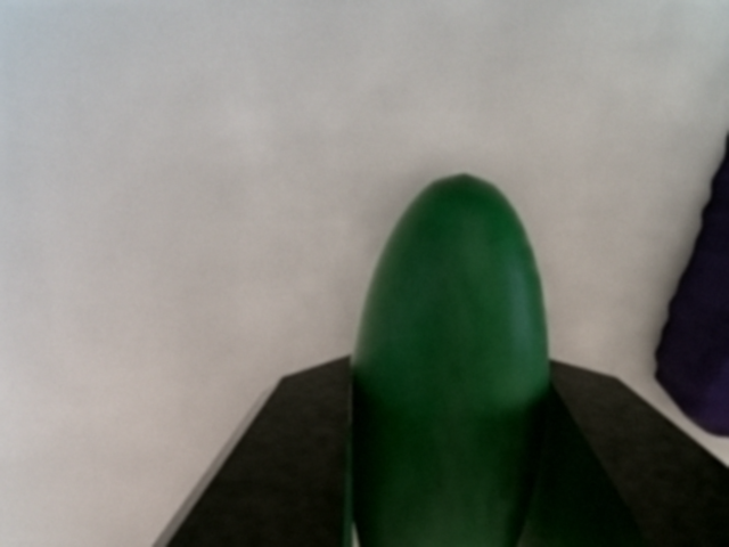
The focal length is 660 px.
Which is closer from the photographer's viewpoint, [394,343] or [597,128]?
[394,343]

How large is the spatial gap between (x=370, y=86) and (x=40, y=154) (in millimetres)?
51

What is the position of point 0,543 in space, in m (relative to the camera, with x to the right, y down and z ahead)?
(-0.067, 0.049, 0.121)

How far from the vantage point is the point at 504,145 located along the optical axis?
0.10 metres

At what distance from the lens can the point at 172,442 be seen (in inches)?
4.51

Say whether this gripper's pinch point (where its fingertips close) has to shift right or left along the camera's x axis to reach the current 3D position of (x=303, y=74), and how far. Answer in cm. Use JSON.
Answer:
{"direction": "left", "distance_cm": 1.7}

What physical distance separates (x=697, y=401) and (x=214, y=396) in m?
0.08

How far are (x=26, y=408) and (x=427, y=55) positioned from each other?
88 millimetres

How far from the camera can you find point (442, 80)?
0.10 metres

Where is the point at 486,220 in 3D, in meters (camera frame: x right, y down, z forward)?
(0.010, -0.004, 0.055)

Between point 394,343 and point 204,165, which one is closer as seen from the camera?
point 394,343

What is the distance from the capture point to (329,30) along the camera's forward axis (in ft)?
0.31

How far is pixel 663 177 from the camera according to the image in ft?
0.33

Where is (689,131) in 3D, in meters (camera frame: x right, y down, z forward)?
(0.049, -0.021, 0.099)

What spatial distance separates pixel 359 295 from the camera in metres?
0.11

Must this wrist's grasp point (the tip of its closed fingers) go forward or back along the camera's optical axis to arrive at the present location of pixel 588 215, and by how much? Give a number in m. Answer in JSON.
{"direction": "forward", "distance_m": 0.030}

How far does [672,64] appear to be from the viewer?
0.10m

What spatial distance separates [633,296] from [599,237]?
0.01 metres

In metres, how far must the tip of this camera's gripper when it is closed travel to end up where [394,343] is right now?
0.02

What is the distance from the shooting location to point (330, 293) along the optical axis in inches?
4.20

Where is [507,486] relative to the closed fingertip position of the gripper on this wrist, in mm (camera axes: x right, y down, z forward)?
(5, -1, -13)

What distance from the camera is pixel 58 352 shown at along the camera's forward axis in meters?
0.11

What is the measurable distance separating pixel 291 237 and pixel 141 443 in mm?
46

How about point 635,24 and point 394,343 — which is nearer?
point 394,343
